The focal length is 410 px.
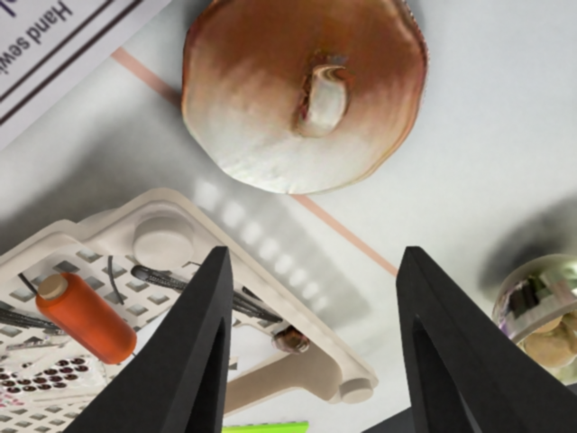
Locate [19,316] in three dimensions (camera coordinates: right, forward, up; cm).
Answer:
(-12.7, 19.4, -4.7)

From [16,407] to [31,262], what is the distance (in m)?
0.157

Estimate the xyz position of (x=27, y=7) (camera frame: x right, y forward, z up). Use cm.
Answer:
(-6.8, 10.6, 5.4)

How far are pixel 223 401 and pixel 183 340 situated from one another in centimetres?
3.3

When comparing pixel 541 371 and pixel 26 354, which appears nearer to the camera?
pixel 541 371

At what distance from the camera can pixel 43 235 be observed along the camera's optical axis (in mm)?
148

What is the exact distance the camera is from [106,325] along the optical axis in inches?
7.47

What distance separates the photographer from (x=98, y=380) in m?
0.245

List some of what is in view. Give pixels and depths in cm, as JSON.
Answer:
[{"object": "black snap hair clip", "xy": [26, 320], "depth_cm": 19.8}, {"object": "orange thread spool", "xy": [100, 319], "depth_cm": 18.6}]

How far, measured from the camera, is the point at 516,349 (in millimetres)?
61

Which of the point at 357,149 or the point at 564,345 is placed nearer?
the point at 357,149

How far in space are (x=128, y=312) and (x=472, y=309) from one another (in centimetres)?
18.3

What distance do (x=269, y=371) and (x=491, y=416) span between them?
0.742 feet

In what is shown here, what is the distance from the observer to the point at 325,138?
5.19 inches

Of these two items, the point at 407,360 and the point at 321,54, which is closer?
the point at 407,360

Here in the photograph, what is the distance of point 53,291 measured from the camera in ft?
0.557

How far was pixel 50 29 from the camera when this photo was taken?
0.111m

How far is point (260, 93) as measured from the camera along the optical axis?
0.395ft
